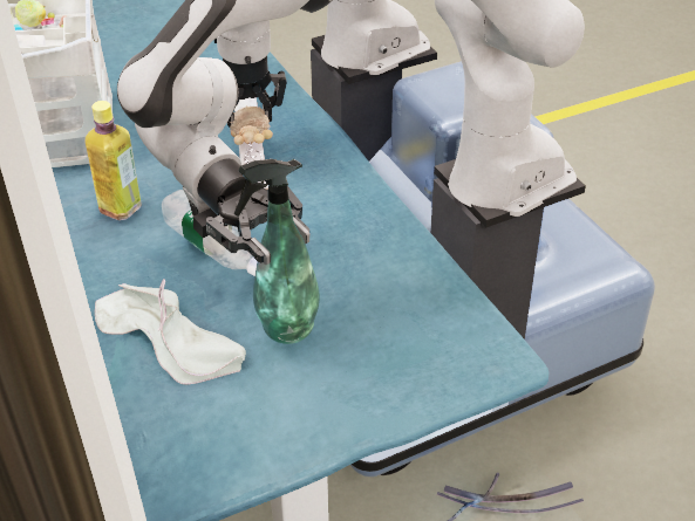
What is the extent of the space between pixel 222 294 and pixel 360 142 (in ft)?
2.269

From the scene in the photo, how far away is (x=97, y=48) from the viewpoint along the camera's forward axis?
6.555 ft

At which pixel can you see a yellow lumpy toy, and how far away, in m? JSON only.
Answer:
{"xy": [29, 16], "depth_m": 1.921}

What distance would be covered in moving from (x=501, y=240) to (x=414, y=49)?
530 mm

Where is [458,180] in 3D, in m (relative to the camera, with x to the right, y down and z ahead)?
(0.189, -0.135, 1.846)

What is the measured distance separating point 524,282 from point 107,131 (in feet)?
2.592

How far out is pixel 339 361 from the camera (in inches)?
62.54

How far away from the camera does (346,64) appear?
2.164m

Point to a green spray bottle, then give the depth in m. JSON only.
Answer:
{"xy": [291, 280], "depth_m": 1.508}

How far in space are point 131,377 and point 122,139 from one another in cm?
40.9

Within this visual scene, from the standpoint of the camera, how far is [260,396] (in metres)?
1.539

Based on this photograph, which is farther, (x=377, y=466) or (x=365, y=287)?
(x=377, y=466)

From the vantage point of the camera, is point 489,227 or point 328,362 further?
point 489,227

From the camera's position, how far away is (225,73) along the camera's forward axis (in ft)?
5.148

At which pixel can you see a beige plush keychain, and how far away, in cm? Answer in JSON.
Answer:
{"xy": [252, 123], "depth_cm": 189.9}

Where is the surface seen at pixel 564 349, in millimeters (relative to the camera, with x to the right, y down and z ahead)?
(444, 182, 2222)

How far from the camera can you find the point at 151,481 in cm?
142.9

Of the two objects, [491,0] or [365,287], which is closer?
[491,0]

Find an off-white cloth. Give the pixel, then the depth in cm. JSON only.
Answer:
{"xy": [158, 317], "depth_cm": 165.0}

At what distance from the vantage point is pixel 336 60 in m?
2.169

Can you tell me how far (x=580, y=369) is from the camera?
2300 millimetres
